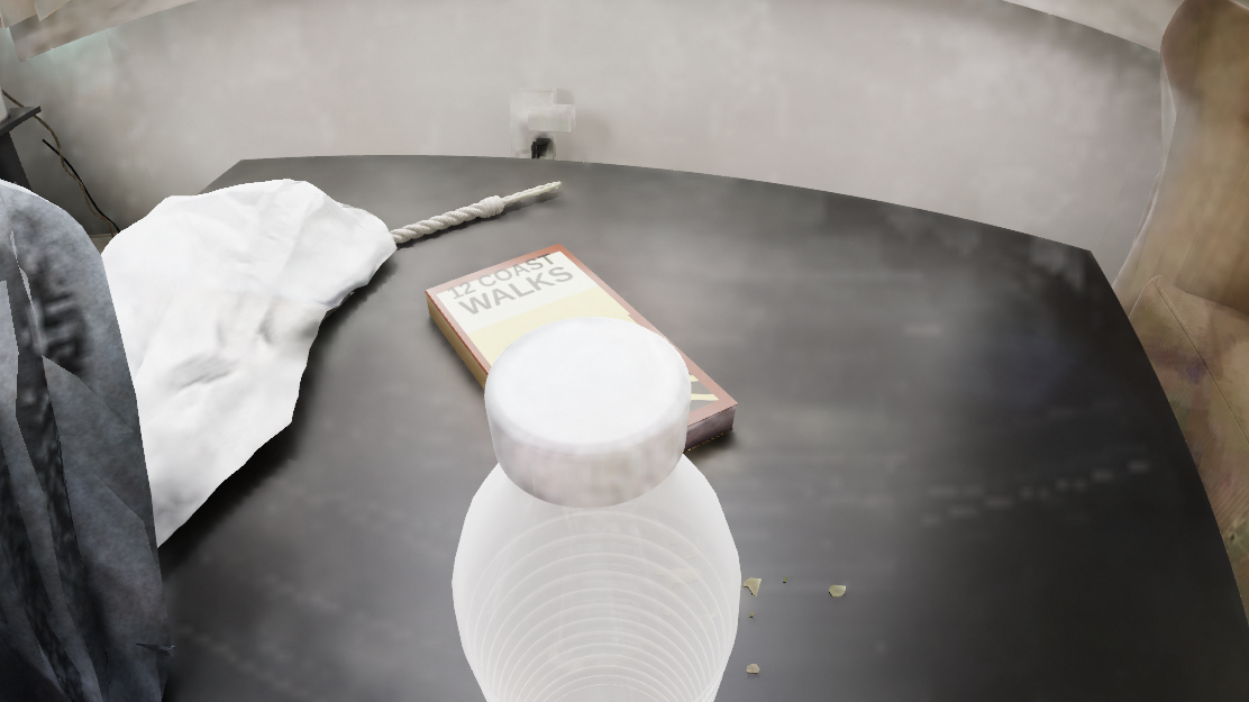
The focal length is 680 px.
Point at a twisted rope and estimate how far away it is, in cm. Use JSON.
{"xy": [485, 210], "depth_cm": 51.6}
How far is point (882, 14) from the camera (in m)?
0.743
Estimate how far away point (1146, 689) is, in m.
0.250
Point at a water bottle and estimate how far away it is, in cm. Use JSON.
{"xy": [657, 603], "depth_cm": 10.7}
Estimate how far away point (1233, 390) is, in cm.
41.9
